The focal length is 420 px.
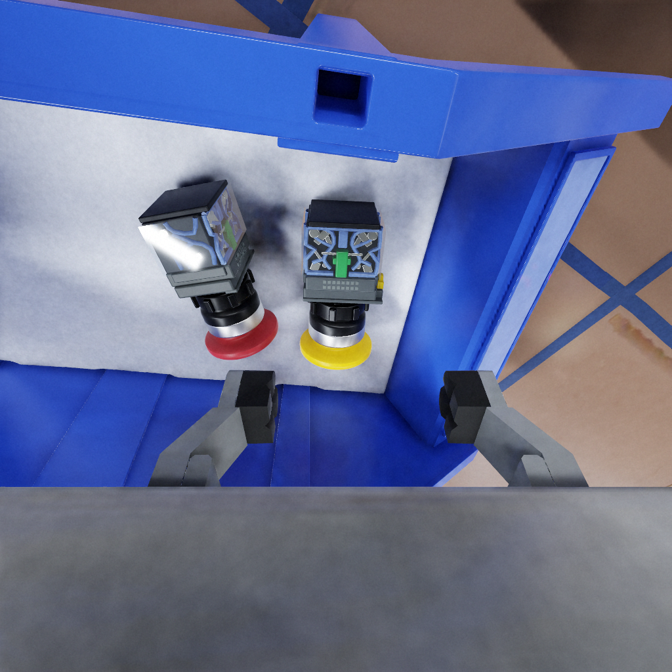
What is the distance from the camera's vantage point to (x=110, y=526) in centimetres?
8.6

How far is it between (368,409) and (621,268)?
6.85 inches

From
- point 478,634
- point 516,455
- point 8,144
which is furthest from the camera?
point 8,144

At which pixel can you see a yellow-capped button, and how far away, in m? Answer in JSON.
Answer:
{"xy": [332, 266], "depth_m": 0.188}

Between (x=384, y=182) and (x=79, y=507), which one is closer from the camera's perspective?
(x=79, y=507)

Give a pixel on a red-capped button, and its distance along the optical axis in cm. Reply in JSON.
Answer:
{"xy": [207, 271], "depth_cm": 18.1}

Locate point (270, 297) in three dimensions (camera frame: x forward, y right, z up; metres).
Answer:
(0.235, -0.036, 0.021)

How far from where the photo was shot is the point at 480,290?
191 mm

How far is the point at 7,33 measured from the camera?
0.213ft

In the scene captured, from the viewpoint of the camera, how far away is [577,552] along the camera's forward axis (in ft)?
0.270

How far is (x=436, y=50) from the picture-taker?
0.605ft

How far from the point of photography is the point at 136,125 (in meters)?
0.179

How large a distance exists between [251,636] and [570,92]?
12.6 cm

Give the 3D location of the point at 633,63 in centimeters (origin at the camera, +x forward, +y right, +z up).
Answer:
(18.8, 13.2, 12.1)

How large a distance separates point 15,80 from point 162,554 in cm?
8.7

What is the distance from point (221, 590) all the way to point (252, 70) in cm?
9.0

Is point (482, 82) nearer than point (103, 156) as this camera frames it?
Yes

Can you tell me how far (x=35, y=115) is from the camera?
17.7 centimetres

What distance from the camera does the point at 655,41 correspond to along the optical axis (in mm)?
183
